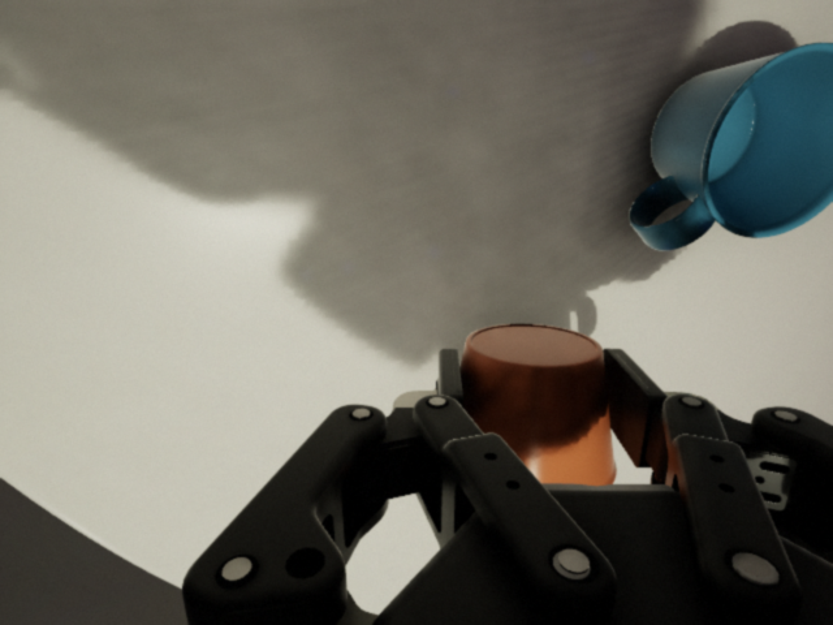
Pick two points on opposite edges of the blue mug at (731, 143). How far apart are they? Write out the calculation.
True span: about 5.6 cm
Edges: (721, 67), (745, 236)
Span in the image = sqrt((745 - 721)^2 + (236 - 67)^2) = 171 px
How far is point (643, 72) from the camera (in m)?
0.178
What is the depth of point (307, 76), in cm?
16.1
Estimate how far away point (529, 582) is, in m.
0.070
